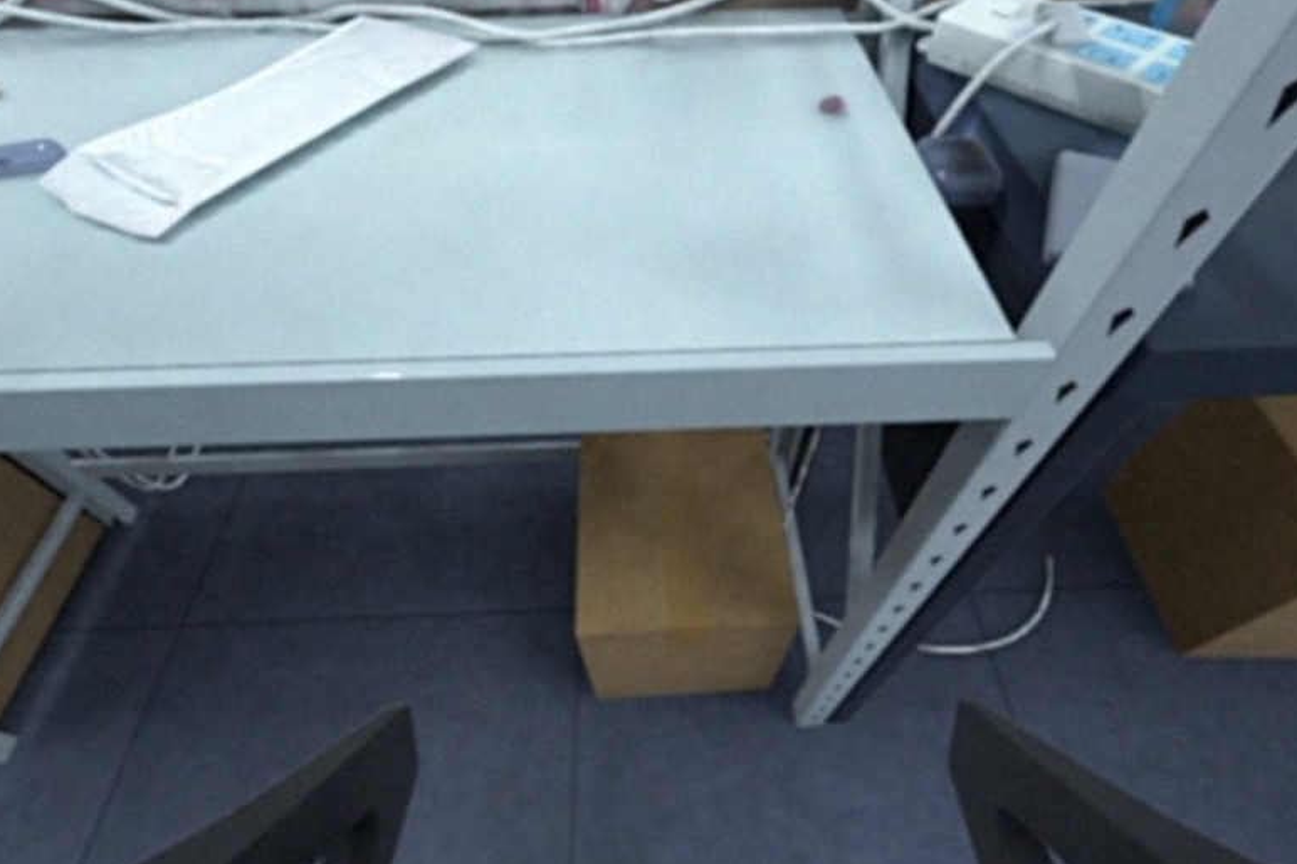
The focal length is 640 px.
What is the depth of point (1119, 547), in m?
1.09
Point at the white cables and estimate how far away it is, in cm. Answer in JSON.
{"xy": [595, 27], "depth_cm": 51.8}
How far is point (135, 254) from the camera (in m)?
0.35
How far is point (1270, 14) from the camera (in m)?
0.20
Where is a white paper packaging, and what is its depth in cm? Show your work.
Pixel: (98, 180)
Edges: (75, 211), (451, 37)
Apparent span = √((451 - 75)² + (211 - 37)²) = 414 px
Actual span ≈ 27.6 cm
Distance from the camera = focal length · actual span / apparent span = 640 · 27.6 / 414 = 42.7 cm
